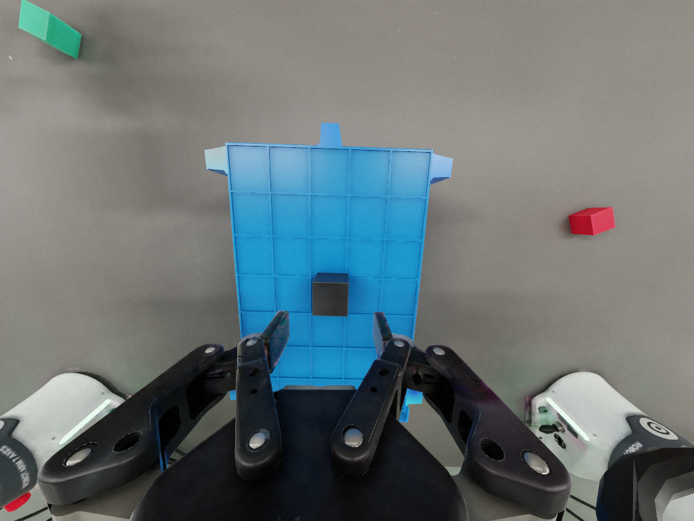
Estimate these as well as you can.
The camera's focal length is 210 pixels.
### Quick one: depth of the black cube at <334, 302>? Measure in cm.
20.2 centimetres.

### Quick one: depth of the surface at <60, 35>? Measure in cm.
29.2 centimetres.

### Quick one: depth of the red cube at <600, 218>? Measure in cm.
33.5 centimetres.

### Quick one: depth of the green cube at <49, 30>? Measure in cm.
28.2 centimetres.

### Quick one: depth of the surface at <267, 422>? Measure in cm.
6.2 centimetres.

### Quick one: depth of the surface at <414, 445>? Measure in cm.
6.3 centimetres.

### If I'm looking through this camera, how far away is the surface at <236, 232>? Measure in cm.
22.3 centimetres.

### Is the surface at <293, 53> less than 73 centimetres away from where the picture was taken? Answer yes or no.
Yes.

